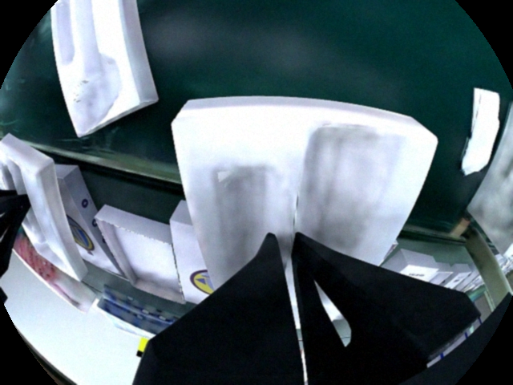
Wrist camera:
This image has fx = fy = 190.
How far are the fingers' ends from the white moulded tray at <54, 246>?
1: 79.4 cm 2: 23.2 cm 3: 42.9 cm 4: 12.5 cm
Answer:
2
What advance is still needed to bring the fingertips level with the white paper slip at <469, 160>?
1: 0.5 cm 2: 2.4 cm 3: 5.1 cm 4: 1.1 cm
Answer:
3
What's the sideways correction so the jaws line up with the white paper slip at <469, 160>?
1: 24.0 cm to the left 2: 24.0 cm to the right
Answer:
2
